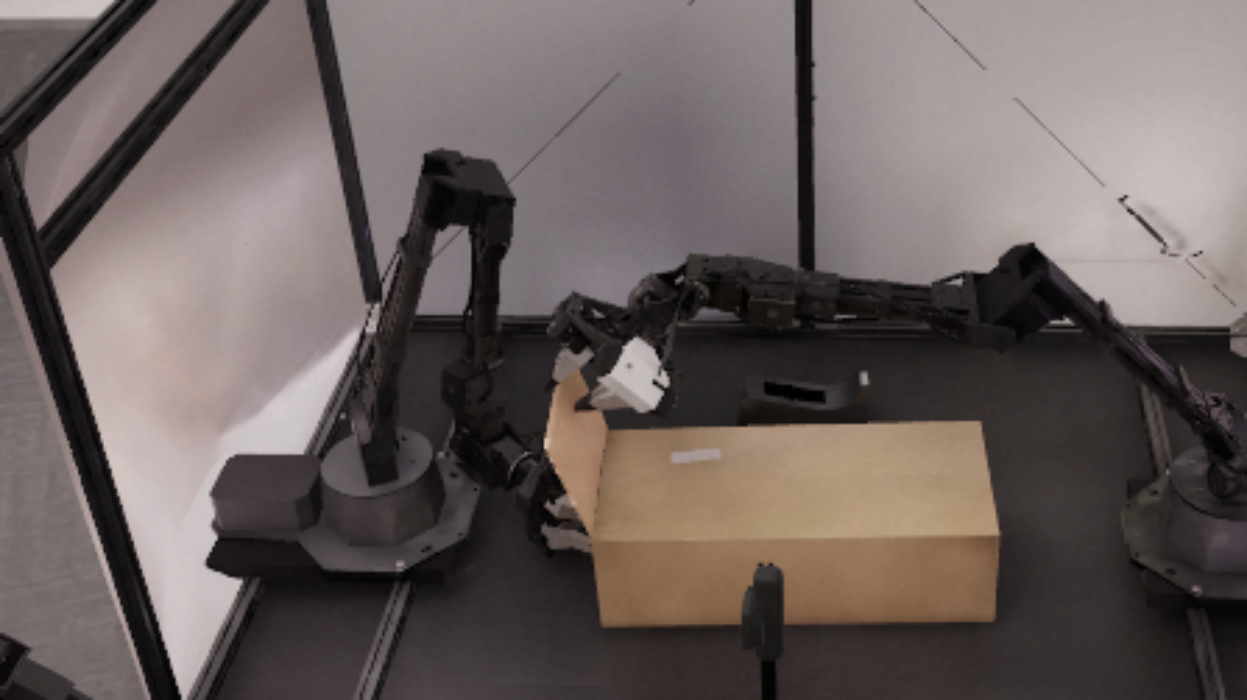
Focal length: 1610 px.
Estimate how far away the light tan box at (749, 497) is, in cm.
167.1
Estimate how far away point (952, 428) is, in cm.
177.3
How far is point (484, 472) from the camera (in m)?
1.795
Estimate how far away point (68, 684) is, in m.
1.299
